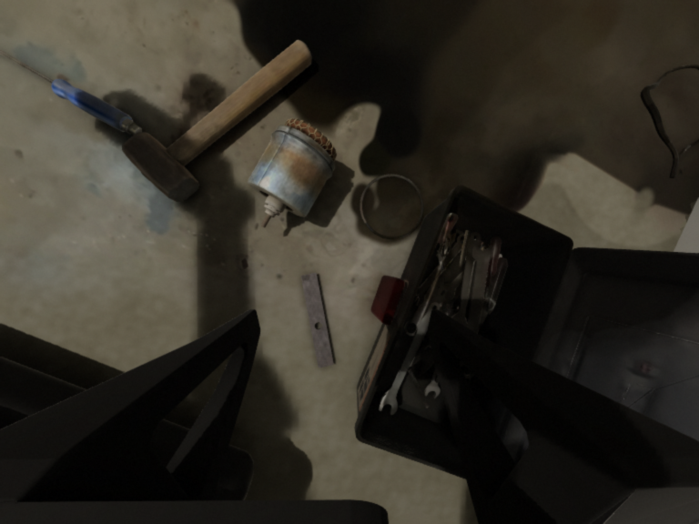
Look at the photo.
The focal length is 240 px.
[INFO] closest to end effector among the rusty metal cylinder and the grey metal bar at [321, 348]: the rusty metal cylinder
[INFO] end effector lateral offset to the hammer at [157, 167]: left: 25.3 cm
[INFO] required vertical TCP shift to the hammer, wrist frame: up: 3.5 cm
[INFO] the spot at [682, 379] left-right offset from the gripper axis: right: 35.4 cm
[INFO] the spot at [160, 449] height off gripper centerline, wrist view: down: 23.2 cm
[INFO] the spot at [160, 449] L-R distance from jaws: left: 20.6 cm
